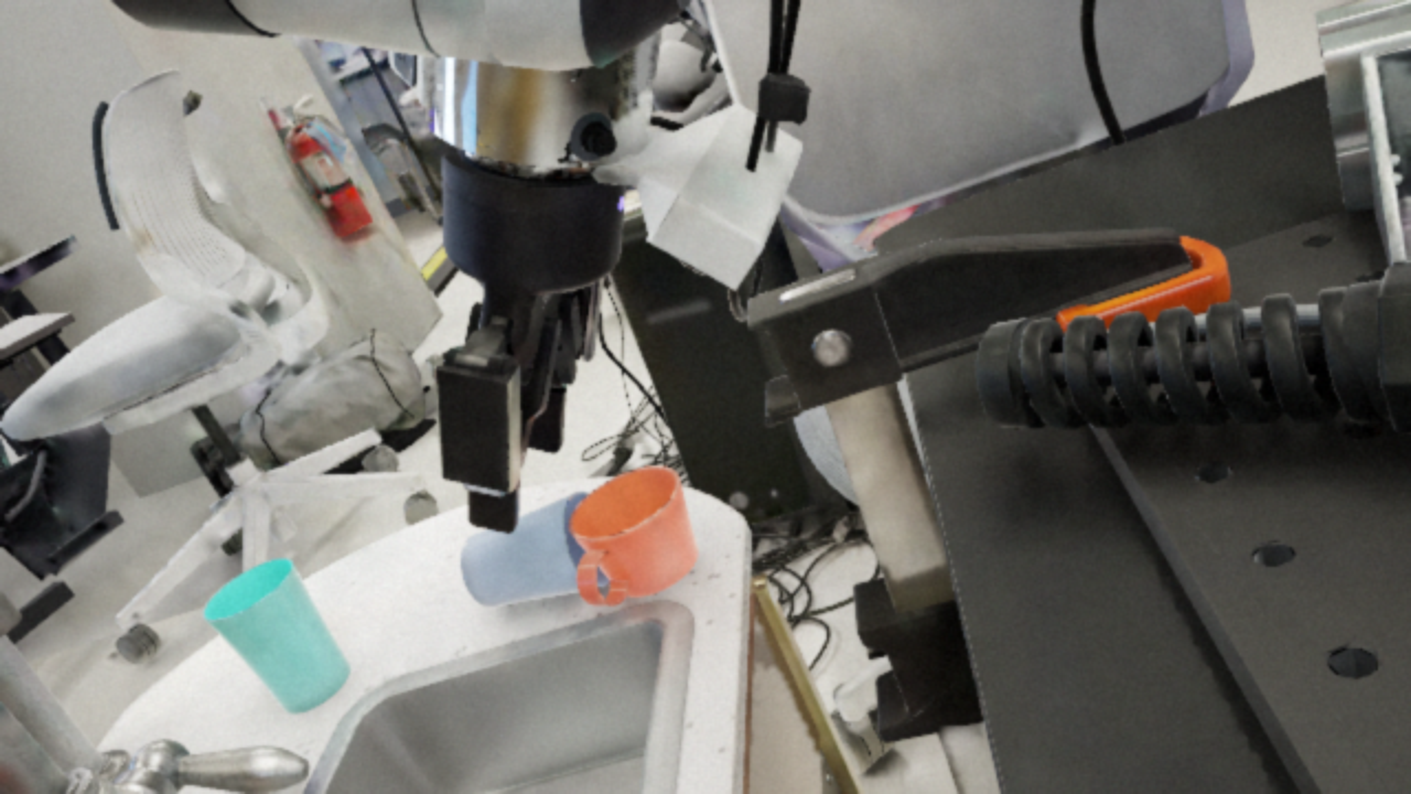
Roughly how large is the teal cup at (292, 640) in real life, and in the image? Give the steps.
Physical span ≈ 7.9 cm
Endpoints: (236, 576), (337, 691)
Span in the image = √((337 - 236)² + (691 - 576)²) = 153 px
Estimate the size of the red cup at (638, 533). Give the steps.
Physical span ≈ 5.2 cm
Endpoints: (582, 548), (690, 520)
Span in the image = √((690 - 582)² + (548 - 520)²) = 112 px
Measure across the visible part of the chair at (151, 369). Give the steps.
Physical span ≈ 59.2 cm
Endpoints: (19, 439), (310, 286)
Span in the image = √((310 - 19)² + (439 - 286)²) = 329 px
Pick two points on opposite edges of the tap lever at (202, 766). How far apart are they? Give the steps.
Physical span ≈ 7.5 cm
Endpoints: (127, 766), (310, 766)
Span in the image = 310 - 127 = 183 px
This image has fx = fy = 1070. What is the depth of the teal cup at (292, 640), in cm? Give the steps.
Depth = focal length × physical span / span in the image = 1070 × 7.9 / 153 = 55.2 cm
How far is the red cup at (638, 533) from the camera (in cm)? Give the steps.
Depth = focal length × physical span / span in the image = 1070 × 5.2 / 112 = 49.7 cm
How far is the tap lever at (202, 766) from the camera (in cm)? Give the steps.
Depth = focal length × physical span / span in the image = 1070 × 7.5 / 183 = 43.9 cm
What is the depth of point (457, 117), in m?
0.39
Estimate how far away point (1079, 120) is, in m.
1.00
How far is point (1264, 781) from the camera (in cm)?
14.7
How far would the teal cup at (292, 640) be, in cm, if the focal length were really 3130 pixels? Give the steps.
Depth = focal length × physical span / span in the image = 3130 × 7.9 / 153 = 161.6 cm
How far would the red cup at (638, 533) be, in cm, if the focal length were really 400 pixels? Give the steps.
Depth = focal length × physical span / span in the image = 400 × 5.2 / 112 = 18.6 cm
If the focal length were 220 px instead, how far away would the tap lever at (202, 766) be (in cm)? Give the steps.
Depth = focal length × physical span / span in the image = 220 × 7.5 / 183 = 9.0 cm
